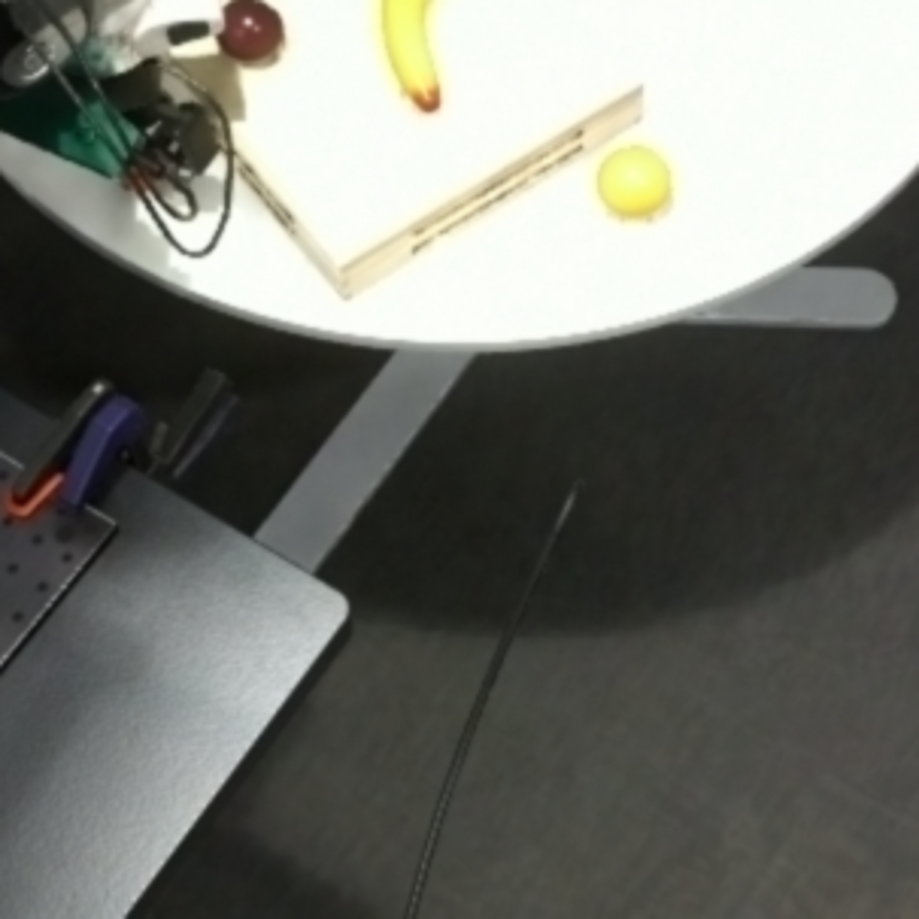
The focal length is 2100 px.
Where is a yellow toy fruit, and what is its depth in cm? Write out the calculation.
Pixel: (629, 195)
Endpoints: (597, 181), (673, 181)
Apparent span = 673 - 597 = 76 px
Real span ~ 6.1 cm
Distance from the camera = focal length * real span / apparent span = 2100 * 6.1 / 76 = 168.6 cm
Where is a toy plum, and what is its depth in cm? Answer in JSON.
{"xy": [265, 34], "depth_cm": 166.9}
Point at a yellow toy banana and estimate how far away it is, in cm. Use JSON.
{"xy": [414, 65], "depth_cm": 167.4}
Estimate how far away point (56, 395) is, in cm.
241.1
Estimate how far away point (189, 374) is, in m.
2.442
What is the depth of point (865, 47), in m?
1.839
